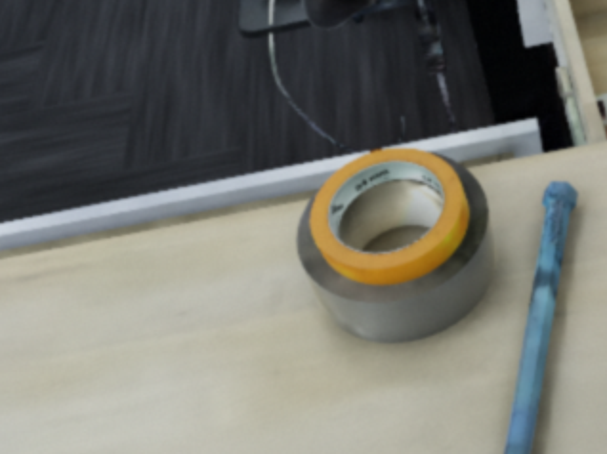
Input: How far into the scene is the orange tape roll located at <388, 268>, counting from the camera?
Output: About 685 millimetres
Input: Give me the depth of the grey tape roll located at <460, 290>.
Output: About 707 millimetres
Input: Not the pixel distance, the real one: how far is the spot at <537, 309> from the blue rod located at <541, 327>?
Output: About 14 millimetres
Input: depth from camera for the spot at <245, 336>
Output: About 770 millimetres
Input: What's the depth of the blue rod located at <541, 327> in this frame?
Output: About 686 millimetres
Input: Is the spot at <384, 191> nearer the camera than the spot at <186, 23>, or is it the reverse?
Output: The spot at <384, 191>
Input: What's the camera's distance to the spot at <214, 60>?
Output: About 2399 millimetres
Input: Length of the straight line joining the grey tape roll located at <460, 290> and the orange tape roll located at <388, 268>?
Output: About 56 millimetres
